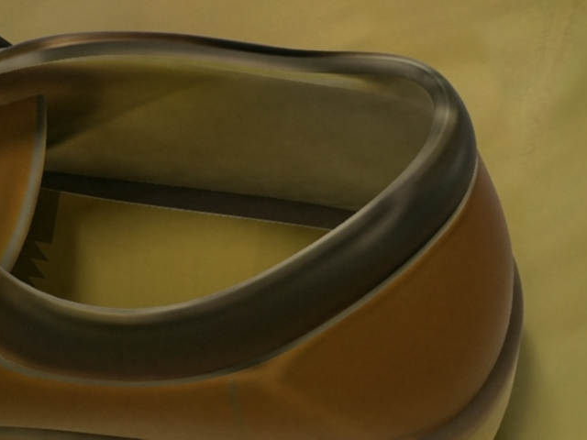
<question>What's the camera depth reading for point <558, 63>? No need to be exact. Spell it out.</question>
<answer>fifty-one centimetres</answer>
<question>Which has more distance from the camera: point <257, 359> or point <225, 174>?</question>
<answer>point <225, 174></answer>
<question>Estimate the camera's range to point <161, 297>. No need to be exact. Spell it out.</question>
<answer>forty-six centimetres</answer>
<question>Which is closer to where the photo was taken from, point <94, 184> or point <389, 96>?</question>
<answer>point <389, 96></answer>
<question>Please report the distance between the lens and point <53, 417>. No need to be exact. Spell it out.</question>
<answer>forty-one centimetres</answer>
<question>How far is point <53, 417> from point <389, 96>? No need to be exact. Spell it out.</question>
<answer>nine centimetres</answer>
